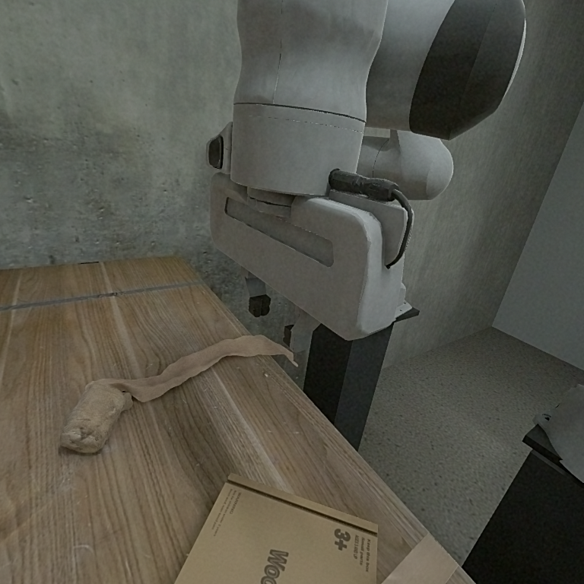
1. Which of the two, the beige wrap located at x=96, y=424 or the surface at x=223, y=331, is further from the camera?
The surface at x=223, y=331
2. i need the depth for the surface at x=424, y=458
144 centimetres
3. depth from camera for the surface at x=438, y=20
21 centimetres
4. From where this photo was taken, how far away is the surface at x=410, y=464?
140 centimetres
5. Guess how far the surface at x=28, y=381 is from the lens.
47 centimetres
